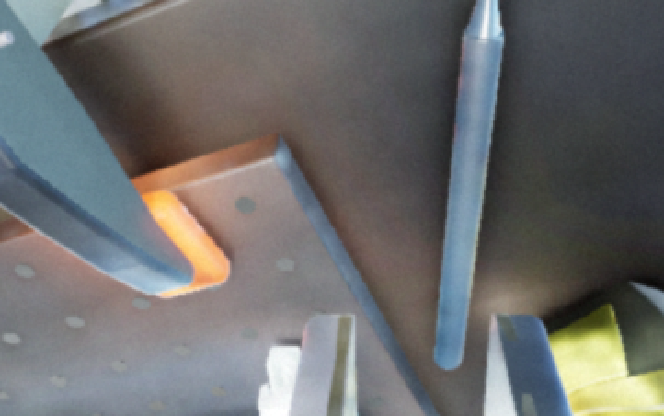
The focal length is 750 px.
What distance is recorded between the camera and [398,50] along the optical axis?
0.645ft

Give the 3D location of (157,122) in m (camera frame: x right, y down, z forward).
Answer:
(-0.049, -0.024, 0.217)

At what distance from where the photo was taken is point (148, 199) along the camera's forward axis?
0.690 feet

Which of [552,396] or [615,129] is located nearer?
[552,396]

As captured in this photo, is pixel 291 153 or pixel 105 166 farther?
pixel 291 153

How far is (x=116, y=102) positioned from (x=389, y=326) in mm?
119

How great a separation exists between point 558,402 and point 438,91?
0.437 ft

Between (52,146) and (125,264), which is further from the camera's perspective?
(125,264)

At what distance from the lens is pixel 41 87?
0.182 meters

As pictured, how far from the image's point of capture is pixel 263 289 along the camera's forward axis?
24.0 centimetres

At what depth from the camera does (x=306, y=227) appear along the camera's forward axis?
0.728ft

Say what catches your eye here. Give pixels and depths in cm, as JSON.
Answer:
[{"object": "writing utensil", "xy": [469, 155], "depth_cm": 20.4}]

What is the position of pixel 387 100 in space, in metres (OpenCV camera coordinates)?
(0.015, -0.029, 0.207)

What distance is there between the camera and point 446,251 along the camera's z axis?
0.759ft

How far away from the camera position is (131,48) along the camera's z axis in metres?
0.202

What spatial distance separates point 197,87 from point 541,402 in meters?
0.150

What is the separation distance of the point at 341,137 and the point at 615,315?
107mm

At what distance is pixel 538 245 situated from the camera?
0.779 feet
